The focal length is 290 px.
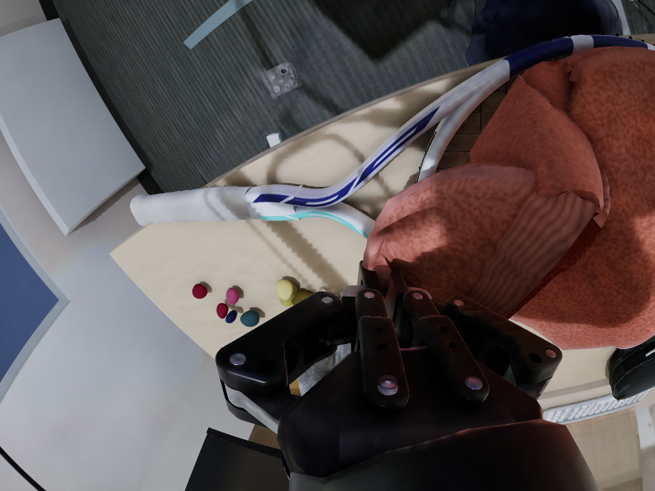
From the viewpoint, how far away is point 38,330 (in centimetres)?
78.8

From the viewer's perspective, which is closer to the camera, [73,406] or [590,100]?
[590,100]

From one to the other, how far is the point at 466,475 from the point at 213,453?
0.671 m

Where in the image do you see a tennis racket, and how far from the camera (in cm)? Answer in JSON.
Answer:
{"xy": [214, 199], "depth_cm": 26.5}

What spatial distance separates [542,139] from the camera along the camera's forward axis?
9.2 centimetres

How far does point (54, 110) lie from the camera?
0.790m

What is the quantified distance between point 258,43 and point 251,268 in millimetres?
863

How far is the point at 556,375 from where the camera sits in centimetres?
34.7

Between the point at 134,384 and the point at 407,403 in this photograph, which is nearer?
the point at 407,403

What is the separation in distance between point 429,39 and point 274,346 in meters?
0.931

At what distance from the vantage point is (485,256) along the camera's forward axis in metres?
0.110

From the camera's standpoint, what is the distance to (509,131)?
0.114m

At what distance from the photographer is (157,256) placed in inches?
16.66

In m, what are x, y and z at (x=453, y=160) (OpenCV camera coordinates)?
(0.098, -0.066, 0.205)

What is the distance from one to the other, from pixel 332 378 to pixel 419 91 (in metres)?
0.190

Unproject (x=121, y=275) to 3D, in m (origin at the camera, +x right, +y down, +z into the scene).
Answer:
(-0.977, 0.144, 1.135)

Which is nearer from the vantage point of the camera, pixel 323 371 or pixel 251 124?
pixel 323 371

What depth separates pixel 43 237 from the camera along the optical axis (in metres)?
0.819
